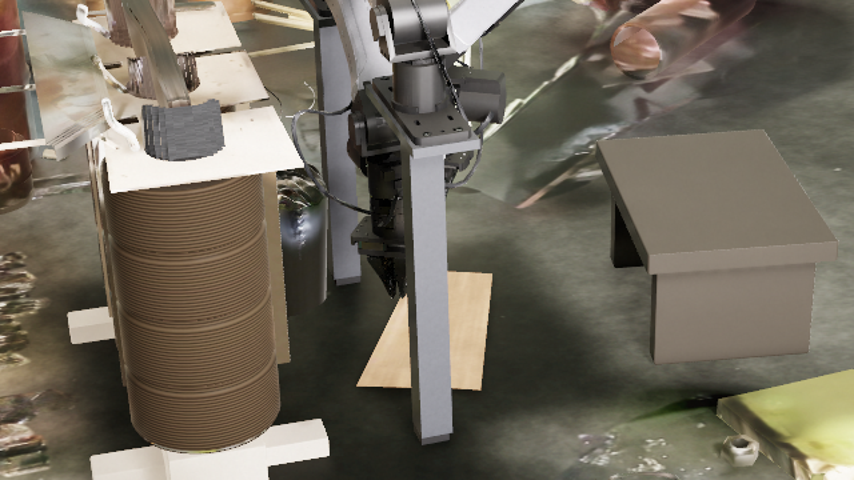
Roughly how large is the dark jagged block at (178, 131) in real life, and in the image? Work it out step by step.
True size ≈ 9.2 cm
Edge pixels: (142, 134), (222, 128)
Size in pixels = √((222 − 142)² + (134 − 128)²) = 80 px
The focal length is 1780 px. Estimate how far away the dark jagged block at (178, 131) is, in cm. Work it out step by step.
Depth = focal length × true size / size in pixels = 1780 × 9.2 / 80 = 204.7 cm
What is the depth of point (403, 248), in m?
2.331
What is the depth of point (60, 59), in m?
2.229
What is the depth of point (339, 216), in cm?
265.4
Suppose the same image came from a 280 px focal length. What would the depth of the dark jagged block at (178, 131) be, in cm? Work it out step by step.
Depth = focal length × true size / size in pixels = 280 × 9.2 / 80 = 32.2 cm
